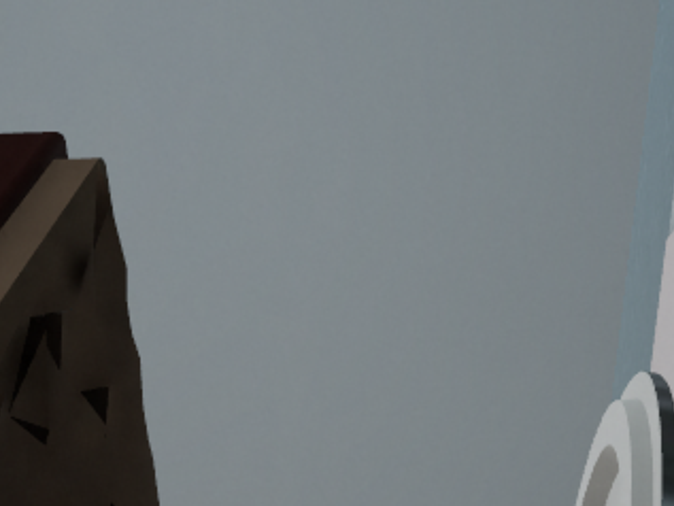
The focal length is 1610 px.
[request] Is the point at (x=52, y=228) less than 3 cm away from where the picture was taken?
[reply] no
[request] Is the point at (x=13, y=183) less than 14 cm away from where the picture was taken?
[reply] yes
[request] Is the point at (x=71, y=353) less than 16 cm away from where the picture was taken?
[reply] yes
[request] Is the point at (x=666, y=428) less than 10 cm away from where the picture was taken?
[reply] no
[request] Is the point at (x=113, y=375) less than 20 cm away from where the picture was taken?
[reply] yes
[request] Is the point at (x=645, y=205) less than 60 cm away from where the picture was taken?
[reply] no
